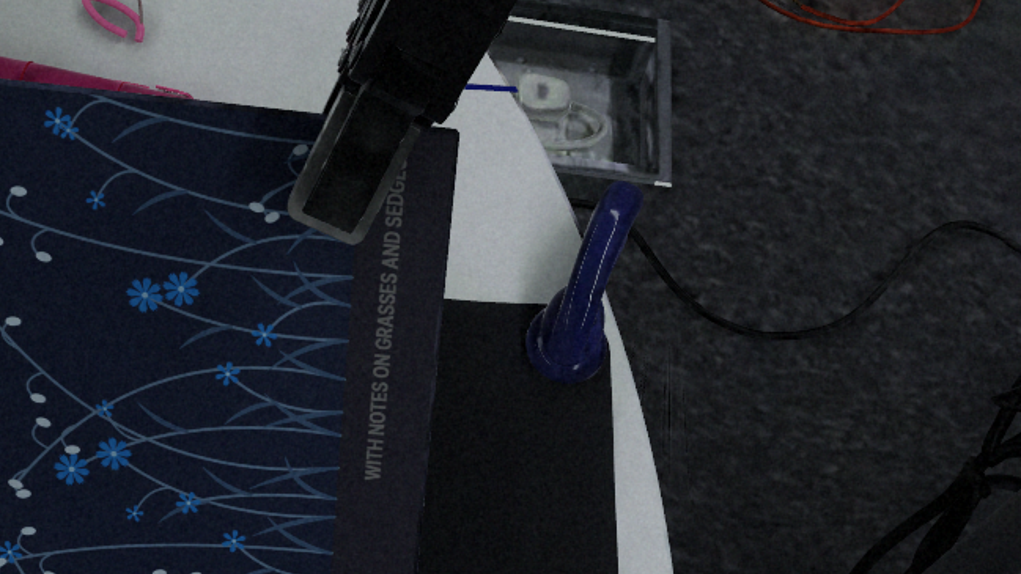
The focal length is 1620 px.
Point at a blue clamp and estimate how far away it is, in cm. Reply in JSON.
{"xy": [575, 354], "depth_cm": 64.8}
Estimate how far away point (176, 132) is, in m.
0.45
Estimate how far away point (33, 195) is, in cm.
44.8
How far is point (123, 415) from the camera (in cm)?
47.8
